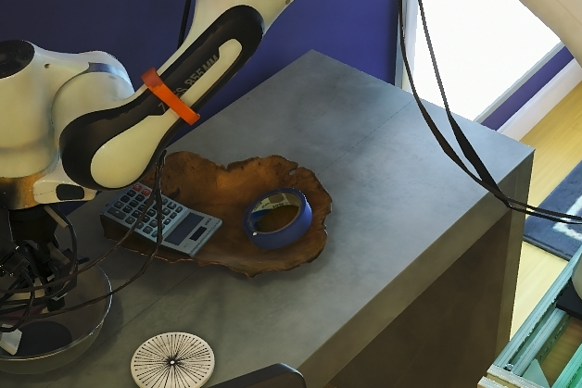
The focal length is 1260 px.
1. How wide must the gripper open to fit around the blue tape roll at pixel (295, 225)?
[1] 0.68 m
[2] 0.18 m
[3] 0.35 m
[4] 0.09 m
[4]
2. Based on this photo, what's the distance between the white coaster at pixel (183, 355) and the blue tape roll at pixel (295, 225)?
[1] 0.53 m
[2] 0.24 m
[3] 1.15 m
[2]
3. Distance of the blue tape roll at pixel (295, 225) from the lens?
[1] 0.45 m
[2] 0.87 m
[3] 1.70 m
[3]
